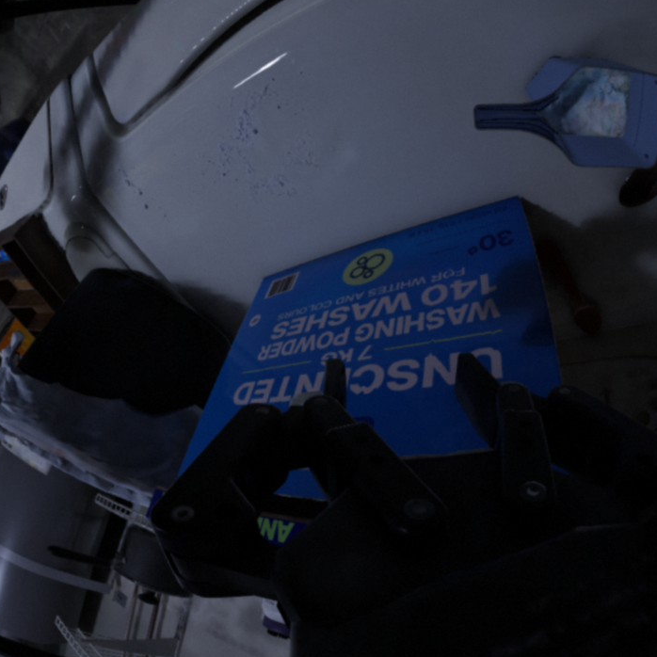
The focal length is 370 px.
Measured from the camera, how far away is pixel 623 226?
0.260 m

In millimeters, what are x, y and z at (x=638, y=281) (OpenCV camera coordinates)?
(333, -41, 301)

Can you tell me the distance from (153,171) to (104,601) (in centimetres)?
144.3

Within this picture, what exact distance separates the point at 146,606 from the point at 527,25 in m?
1.457

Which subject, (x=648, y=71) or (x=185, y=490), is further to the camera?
(x=648, y=71)

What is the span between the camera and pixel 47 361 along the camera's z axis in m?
0.341

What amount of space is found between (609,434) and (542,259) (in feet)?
0.887

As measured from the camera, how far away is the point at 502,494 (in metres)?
0.071

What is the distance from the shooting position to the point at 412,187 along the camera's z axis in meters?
0.294

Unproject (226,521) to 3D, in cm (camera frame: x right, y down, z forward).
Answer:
(-2.1, 4.0, 6.9)

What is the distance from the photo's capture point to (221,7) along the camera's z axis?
0.216 m

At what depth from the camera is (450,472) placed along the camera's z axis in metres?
0.085

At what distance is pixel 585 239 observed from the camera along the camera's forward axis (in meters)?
0.284

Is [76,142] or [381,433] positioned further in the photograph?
[76,142]

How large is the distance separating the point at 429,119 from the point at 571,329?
306 mm

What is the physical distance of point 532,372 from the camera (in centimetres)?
18.0

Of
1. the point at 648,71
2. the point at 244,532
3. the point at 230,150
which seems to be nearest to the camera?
the point at 244,532
